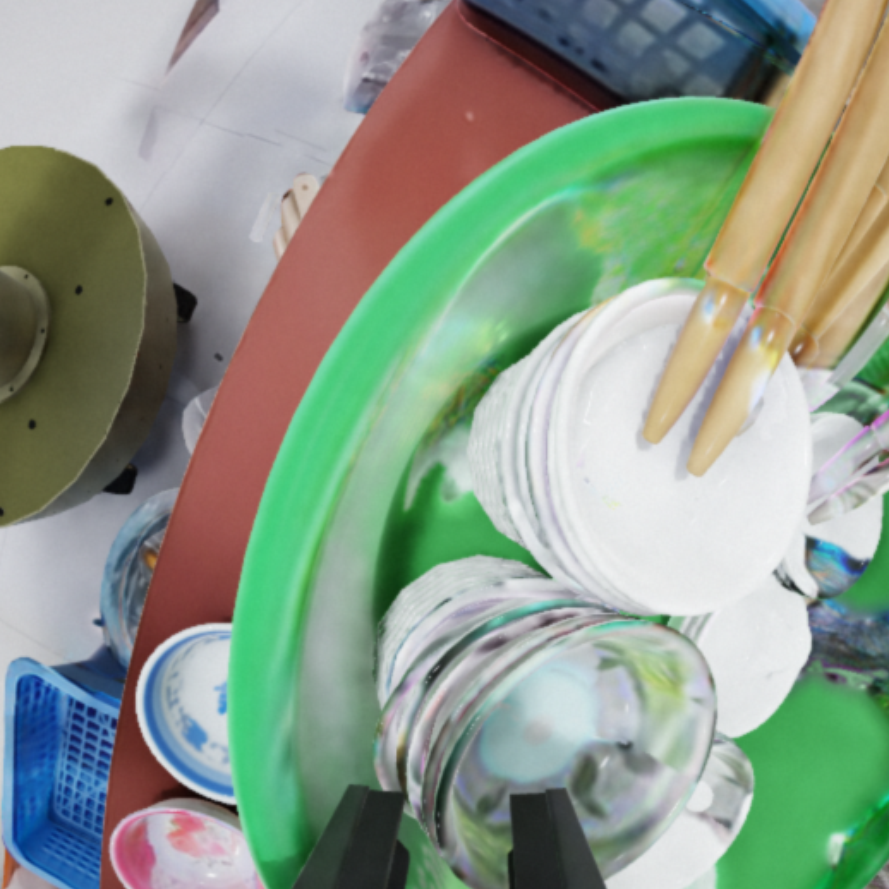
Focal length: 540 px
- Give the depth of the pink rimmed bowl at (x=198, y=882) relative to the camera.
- About 19.3cm.
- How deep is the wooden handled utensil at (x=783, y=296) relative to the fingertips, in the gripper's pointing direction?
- About 3.4cm.
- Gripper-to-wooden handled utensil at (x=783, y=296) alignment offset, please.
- Right by 8.7cm, then up by 12.4cm.
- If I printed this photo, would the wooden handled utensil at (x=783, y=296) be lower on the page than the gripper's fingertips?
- No.
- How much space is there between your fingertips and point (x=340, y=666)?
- About 5.6cm.
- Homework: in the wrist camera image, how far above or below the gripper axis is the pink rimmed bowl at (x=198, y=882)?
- Down by 14.7cm.
